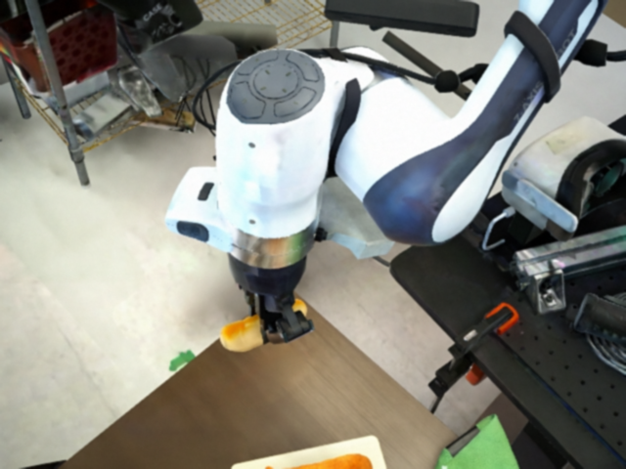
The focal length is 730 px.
(1) Compared with the bread roll seen at (246, 335), is point (254, 187) closer to the camera? (Y/N)
Solution: Y
(2) If I'm looking through this camera, how far away is point (307, 115)?
Solution: 0.50 metres
(3) At what distance from the camera does point (448, 360) appear?
Solution: 1.73 metres
(4) Pick the nearer of point (344, 70) and point (398, 310).
Solution: point (344, 70)
